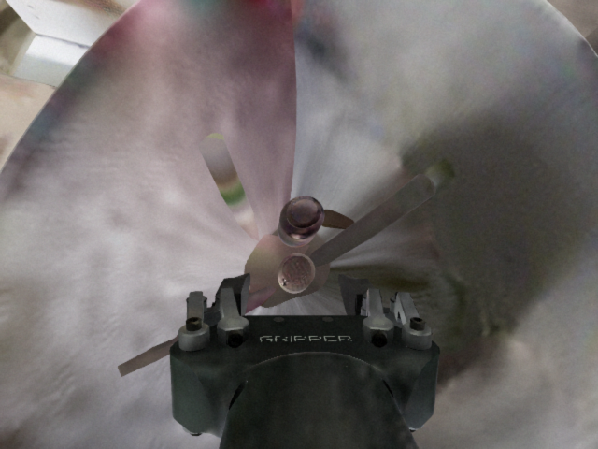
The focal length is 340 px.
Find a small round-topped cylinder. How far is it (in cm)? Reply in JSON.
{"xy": [299, 279], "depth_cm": 22.0}
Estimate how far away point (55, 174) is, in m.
0.15
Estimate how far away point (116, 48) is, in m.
0.15
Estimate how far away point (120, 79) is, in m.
0.16
